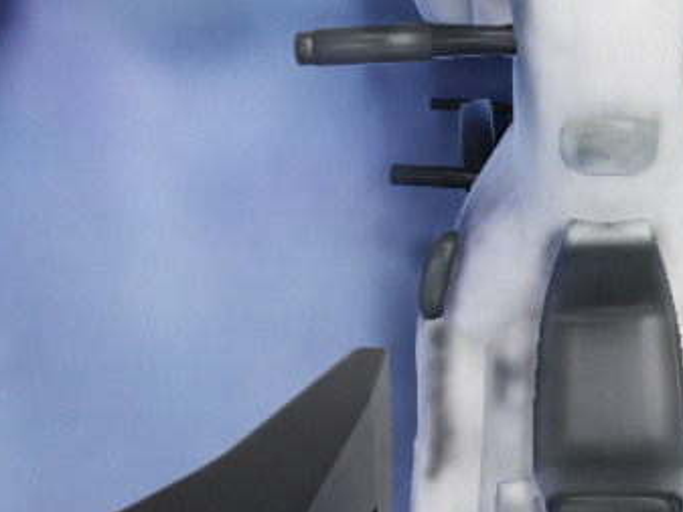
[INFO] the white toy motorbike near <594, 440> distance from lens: 164 mm
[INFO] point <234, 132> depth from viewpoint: 224 mm
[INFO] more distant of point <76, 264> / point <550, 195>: point <76, 264>
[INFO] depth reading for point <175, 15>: 223 mm
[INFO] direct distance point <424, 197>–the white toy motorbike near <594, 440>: 76 mm
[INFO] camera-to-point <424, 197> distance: 230 mm
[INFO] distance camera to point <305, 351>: 223 mm
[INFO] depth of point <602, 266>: 165 mm
